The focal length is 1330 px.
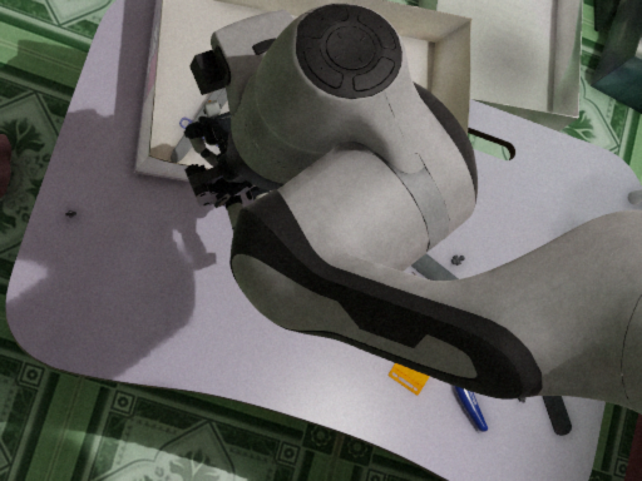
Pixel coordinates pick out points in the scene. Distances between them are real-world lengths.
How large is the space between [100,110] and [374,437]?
41.3cm

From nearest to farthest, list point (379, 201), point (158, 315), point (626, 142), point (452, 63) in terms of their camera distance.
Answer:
point (379, 201)
point (158, 315)
point (452, 63)
point (626, 142)

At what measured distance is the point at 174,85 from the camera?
4.290 feet

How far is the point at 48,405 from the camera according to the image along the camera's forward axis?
1.468m

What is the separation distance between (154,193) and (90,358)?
172mm

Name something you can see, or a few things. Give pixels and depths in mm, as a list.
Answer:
- blue side cutters (472, 408): 1306 mm
- dark grey sanding stick (556, 408): 1337 mm

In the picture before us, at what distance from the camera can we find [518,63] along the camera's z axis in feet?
5.624

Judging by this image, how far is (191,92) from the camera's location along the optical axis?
1.311 metres

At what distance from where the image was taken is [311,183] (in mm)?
868

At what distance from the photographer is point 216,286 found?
1.277 m

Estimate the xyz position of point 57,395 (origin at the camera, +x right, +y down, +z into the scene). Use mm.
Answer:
(-293, 172, 1472)

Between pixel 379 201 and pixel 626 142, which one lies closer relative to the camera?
pixel 379 201

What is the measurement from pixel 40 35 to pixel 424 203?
32.17 inches

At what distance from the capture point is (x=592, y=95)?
173.6 centimetres

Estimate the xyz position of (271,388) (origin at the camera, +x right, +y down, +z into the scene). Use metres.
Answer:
(-0.047, 0.142, 1.270)

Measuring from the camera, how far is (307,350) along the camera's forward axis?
1.287 meters

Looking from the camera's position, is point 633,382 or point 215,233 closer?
point 633,382

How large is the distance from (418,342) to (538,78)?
1005mm
